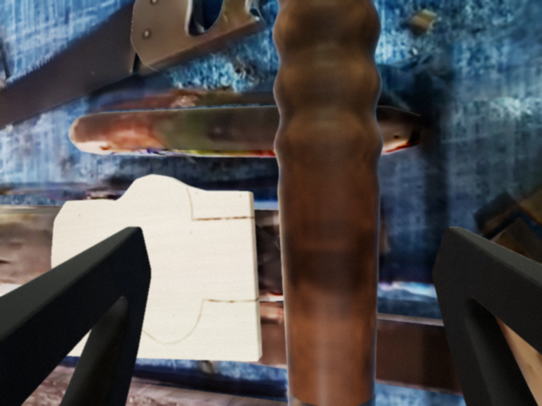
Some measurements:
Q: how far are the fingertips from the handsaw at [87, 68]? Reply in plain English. Around 40.0 cm, I'd say.
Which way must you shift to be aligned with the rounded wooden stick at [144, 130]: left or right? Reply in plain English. Left, as far as I can tell.
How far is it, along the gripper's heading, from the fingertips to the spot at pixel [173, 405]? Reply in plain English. Estimated 13.0 cm.
